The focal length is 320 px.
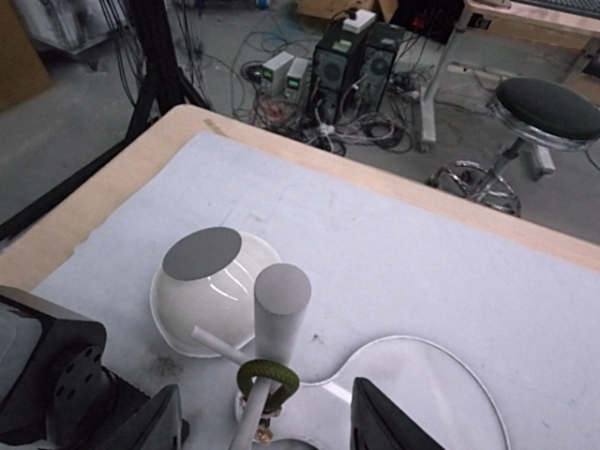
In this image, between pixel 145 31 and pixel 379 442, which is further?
pixel 145 31

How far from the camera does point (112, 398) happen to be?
0.277 metres

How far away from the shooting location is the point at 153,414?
2.80 inches

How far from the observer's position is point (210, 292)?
0.274m

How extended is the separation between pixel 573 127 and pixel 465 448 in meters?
0.962

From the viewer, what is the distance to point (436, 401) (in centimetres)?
31.6

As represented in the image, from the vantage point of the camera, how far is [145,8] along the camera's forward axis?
1060 millimetres

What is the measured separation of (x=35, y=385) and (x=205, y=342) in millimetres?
97

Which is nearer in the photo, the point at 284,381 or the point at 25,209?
the point at 284,381

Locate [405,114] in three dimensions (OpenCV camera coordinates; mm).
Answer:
(579, -605, 1761)

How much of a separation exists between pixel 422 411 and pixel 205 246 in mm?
264

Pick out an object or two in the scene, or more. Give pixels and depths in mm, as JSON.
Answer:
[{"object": "keychain", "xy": [261, 367], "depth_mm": 140}]

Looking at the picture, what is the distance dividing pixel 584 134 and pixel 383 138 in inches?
30.92

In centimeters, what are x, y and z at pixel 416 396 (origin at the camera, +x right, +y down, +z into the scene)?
(11.6, 16.9, 31.7)

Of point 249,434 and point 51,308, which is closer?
point 249,434

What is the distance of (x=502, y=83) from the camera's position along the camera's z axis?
3.308ft

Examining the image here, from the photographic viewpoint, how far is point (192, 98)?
1.343m

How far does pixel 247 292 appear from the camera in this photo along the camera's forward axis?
11.18 inches
